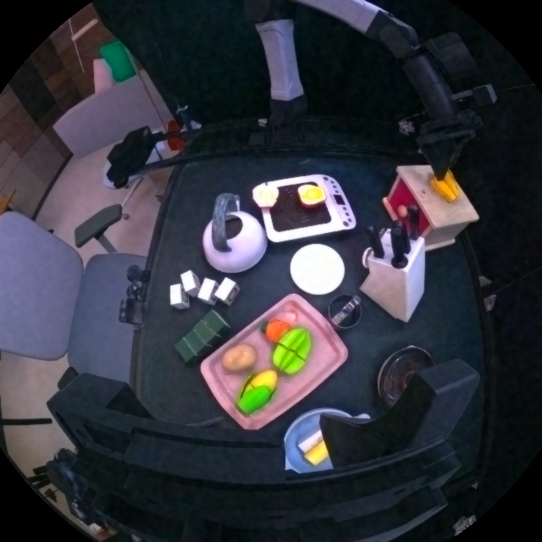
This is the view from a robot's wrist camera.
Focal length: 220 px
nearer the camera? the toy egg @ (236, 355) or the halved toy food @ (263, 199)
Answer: The toy egg
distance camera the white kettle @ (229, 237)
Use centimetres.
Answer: 44.6 cm
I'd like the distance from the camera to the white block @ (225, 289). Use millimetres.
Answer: 367 mm
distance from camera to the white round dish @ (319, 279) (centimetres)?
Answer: 39.6 cm
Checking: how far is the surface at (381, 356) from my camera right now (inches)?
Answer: 13.2 in
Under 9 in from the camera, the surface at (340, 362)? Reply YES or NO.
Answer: NO
